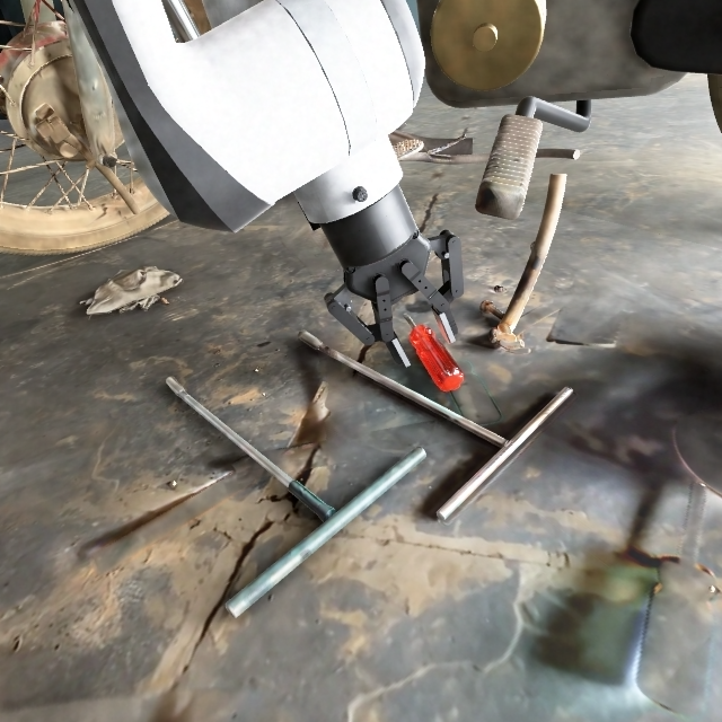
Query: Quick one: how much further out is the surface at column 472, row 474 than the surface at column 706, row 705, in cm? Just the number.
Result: 15.1
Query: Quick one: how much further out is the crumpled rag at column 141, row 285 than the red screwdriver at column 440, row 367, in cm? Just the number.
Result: 25.8
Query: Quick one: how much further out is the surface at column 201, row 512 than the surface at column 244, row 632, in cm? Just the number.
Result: 8.8
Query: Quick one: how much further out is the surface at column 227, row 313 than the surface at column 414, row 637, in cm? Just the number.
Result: 38.6
